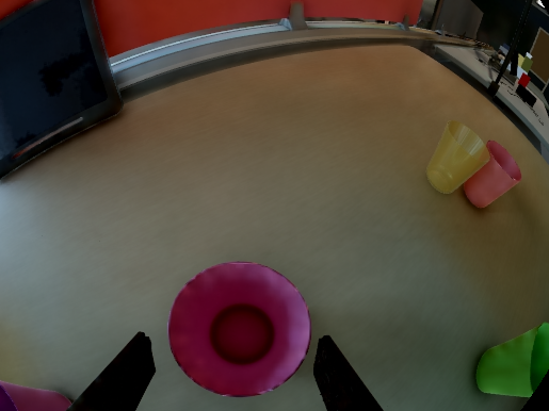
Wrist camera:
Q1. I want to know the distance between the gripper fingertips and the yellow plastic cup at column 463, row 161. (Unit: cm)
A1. 30.6

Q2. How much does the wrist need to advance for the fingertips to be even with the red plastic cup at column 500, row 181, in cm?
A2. 8.6

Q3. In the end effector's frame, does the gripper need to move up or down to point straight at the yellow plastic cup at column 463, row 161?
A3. up

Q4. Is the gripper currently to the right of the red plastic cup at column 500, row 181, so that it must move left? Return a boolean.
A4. false

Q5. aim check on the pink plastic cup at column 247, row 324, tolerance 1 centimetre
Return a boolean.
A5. false

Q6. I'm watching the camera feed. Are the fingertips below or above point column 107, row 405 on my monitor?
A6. above

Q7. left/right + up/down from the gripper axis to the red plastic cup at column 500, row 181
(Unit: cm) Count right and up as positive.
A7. [33.7, 9.9]

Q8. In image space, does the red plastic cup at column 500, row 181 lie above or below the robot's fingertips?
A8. above

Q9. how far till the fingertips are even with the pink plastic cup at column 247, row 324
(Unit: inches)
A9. 3.1

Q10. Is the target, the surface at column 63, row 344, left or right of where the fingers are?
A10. left

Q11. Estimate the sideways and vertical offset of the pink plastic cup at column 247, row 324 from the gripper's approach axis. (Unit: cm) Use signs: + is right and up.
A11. [0.8, -2.3]

